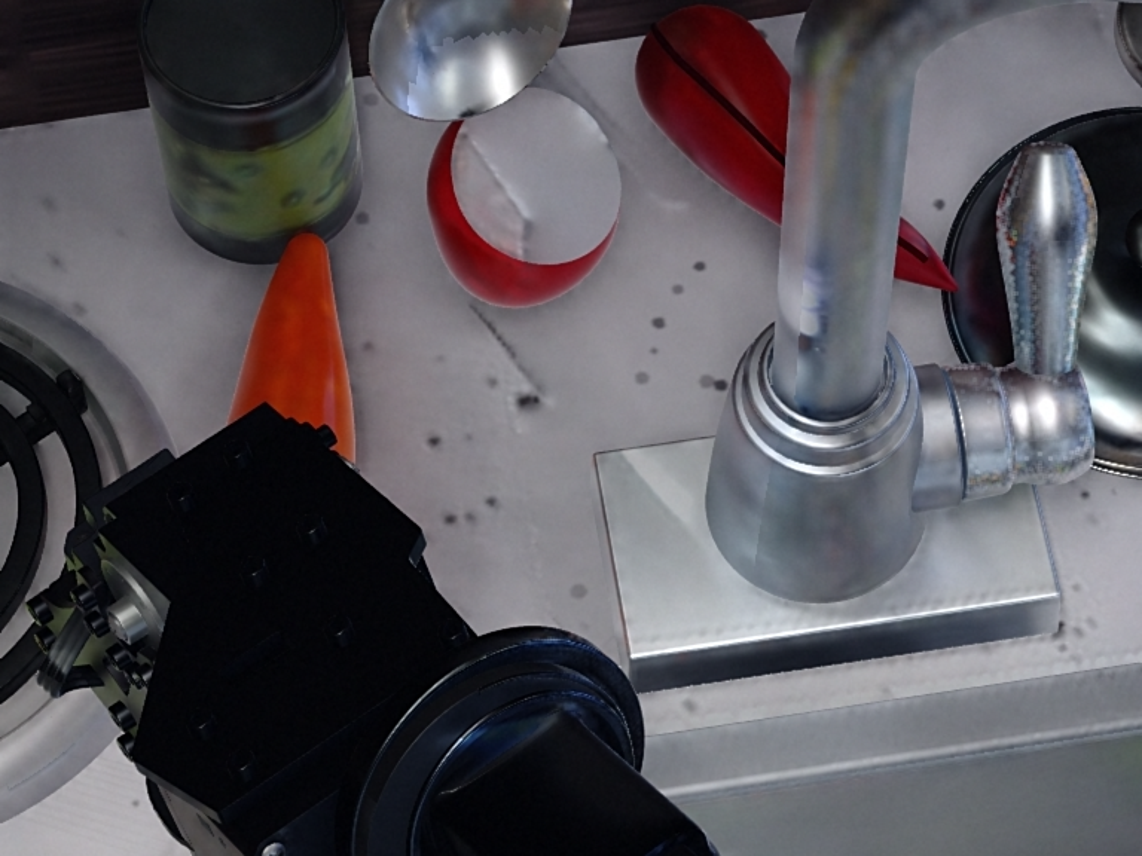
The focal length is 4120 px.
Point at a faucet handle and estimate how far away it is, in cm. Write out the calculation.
Pixel: (1043, 278)
Edge pixels: (1016, 482), (1020, 150)
Size in the image = sqrt((1020 - 1016)^2 + (482 - 150)^2) = 332 px
True size ≈ 6.8 cm
Distance = focal length * true size / size in the image = 4120 * 6.8 / 332 = 84.4 cm
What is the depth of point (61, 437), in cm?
87.9
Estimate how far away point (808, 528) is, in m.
0.83
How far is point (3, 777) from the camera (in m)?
0.85
